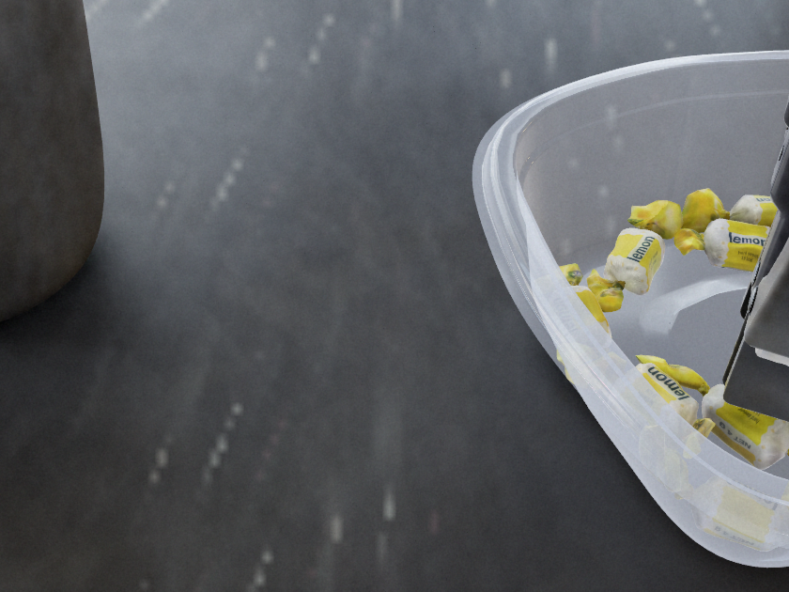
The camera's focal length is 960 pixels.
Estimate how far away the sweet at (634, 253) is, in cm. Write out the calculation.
Physical size ~ 1.6 cm
Endpoints: (616, 241), (657, 269)
Apparent size = sqrt((657 - 616)**2 + (269 - 241)**2) = 50 px
Distance from the camera = focal length * physical size / apparent size = 960 * 1.6 / 50 = 30.7 cm
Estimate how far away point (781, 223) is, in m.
0.202
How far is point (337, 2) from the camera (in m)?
0.442
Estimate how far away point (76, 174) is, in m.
0.262
